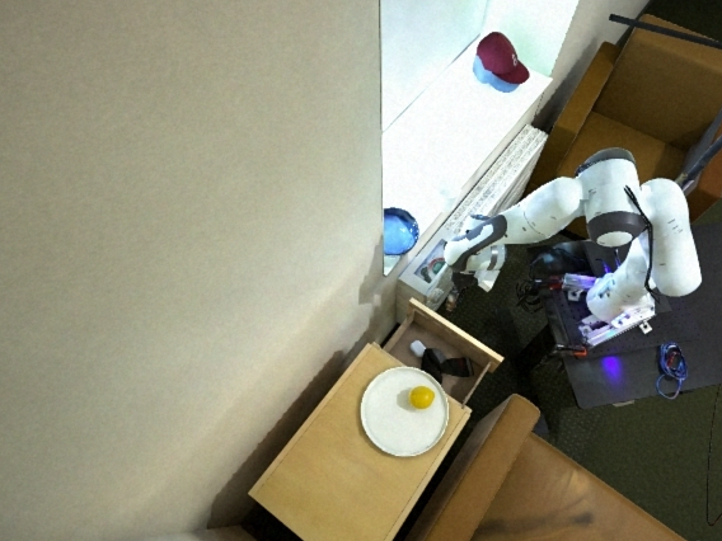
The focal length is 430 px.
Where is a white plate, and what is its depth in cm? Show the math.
Pixel: (407, 434)
Endpoints: (404, 367), (404, 455)
Apparent span = 455 − 367 = 88 px
Real span ≈ 26.2 cm
Distance from the camera = focal length × real span ÷ apparent span = 430 × 26.2 ÷ 88 = 128.0 cm
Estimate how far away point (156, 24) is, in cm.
41.8
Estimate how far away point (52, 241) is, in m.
0.45
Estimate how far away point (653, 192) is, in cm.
90.3
